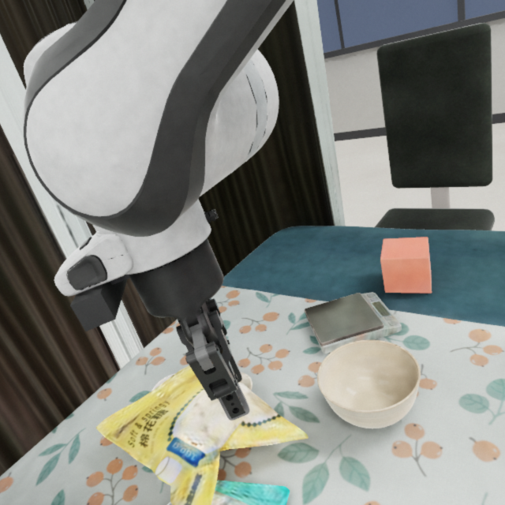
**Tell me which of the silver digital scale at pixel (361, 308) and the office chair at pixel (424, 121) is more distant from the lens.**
The office chair

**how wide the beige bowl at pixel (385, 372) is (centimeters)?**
Roughly 11.5 centimetres

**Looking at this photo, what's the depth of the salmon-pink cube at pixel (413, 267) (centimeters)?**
Roughly 68.8 centimetres

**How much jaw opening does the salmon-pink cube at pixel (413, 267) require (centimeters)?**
Roughly 7.6 centimetres

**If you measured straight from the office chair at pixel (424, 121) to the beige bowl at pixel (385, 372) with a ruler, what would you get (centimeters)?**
Roughly 113.6 centimetres

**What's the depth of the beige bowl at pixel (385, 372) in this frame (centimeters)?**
Roughly 55.1 centimetres

